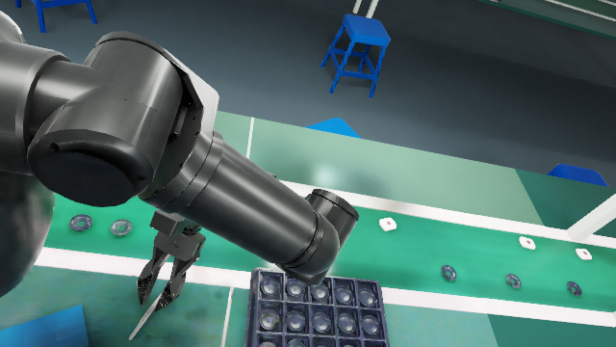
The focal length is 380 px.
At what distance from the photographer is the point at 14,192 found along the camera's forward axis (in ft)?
1.10

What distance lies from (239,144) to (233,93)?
1395 mm

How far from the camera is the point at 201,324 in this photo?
78.8 cm

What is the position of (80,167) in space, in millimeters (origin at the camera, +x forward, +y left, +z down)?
(278, 165, -5)

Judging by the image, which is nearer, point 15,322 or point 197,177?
point 197,177

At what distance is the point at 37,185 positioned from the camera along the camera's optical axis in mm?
365

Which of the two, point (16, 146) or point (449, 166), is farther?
point (449, 166)

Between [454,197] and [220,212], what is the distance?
41.69 inches

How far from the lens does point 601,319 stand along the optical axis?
1072mm

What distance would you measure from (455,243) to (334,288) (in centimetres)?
43.3

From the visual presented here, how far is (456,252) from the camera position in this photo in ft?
3.62

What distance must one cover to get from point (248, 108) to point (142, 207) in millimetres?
1551

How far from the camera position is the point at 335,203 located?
20.01 inches

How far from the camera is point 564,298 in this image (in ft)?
3.59

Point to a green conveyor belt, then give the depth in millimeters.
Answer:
(397, 249), 1054 millimeters

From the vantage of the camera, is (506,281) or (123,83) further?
(506,281)

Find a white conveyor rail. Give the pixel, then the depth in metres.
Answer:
(136, 266), 0.830 metres

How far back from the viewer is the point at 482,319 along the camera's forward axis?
97.3 cm

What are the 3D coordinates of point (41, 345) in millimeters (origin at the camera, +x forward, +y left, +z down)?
(690, 478, 309)
